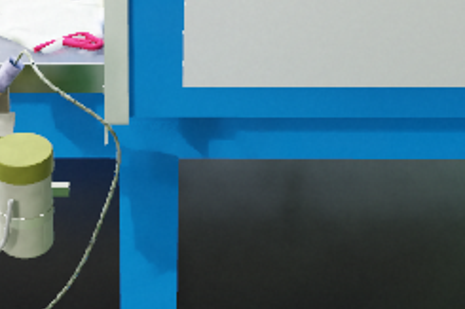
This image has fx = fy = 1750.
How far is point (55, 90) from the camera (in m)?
2.05
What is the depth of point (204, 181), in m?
3.33
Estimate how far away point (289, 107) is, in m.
2.09
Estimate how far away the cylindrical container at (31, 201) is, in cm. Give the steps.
True size ~ 15.2 cm
Edge pixels: (24, 133), (37, 255)
Size in the image = sqrt((37 - 24)**2 + (255 - 133)**2) = 123 px
Depth = focal length * true size / size in the image = 1750 * 15.2 / 123 = 216.3 cm
